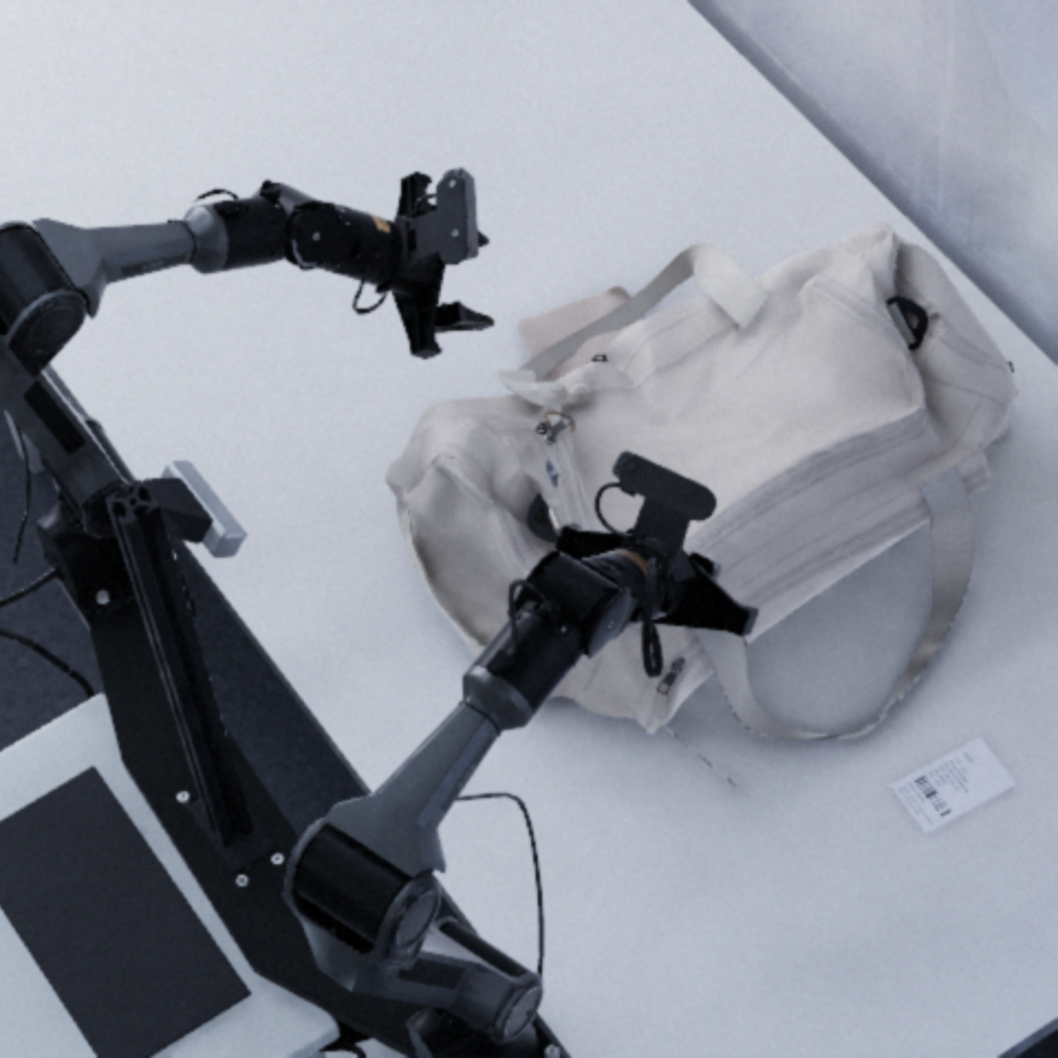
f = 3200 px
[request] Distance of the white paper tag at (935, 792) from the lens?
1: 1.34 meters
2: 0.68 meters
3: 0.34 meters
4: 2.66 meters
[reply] 4
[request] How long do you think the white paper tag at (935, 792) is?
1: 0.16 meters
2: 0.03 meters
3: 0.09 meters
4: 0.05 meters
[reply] 3
